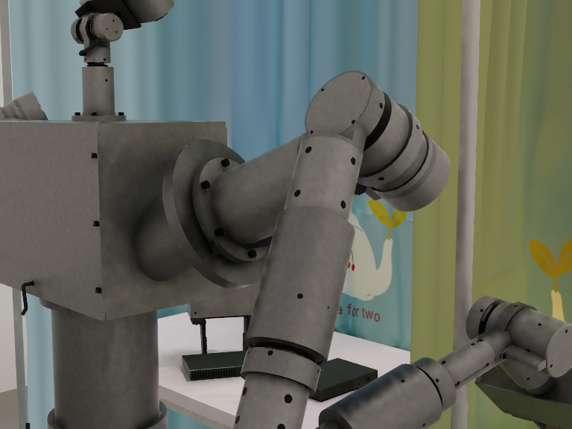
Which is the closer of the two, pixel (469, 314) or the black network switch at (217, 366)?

pixel (469, 314)

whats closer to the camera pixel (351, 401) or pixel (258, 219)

pixel (351, 401)

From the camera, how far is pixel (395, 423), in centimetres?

67

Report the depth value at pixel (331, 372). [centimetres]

148

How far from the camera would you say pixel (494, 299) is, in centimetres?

82

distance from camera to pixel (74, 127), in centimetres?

86

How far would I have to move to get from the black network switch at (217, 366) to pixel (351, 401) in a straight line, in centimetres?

86

